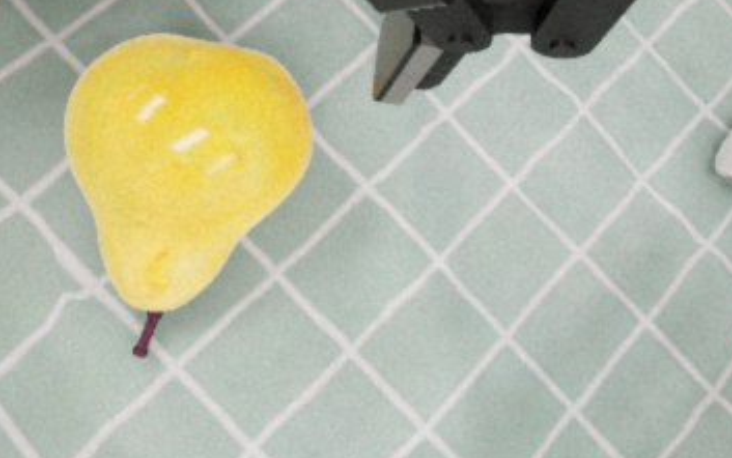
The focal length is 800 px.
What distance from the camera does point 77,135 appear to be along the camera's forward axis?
0.787 ft

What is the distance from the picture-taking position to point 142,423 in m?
0.277

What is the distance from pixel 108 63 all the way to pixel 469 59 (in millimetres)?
153

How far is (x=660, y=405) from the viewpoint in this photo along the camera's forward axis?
320 millimetres

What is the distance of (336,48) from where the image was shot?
31.7 cm

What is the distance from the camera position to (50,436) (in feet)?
0.885

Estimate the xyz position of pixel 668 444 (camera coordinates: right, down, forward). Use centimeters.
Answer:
(12.1, 8.6, 31.8)

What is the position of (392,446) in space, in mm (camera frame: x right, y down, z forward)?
(10, 79, 294)

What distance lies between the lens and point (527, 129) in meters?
0.332

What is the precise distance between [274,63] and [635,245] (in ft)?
0.566

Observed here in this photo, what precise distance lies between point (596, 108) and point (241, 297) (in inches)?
6.71

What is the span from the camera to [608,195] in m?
0.334

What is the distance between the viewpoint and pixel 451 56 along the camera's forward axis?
6.68 inches

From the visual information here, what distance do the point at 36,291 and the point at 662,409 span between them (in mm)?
241
